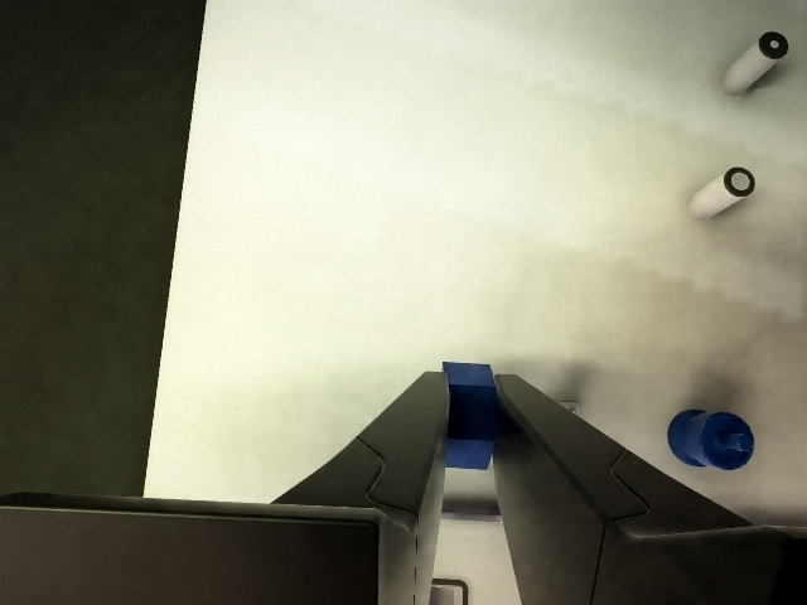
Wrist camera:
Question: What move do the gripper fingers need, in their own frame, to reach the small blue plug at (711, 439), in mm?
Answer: right 61 mm, down 22 mm and forward 22 mm

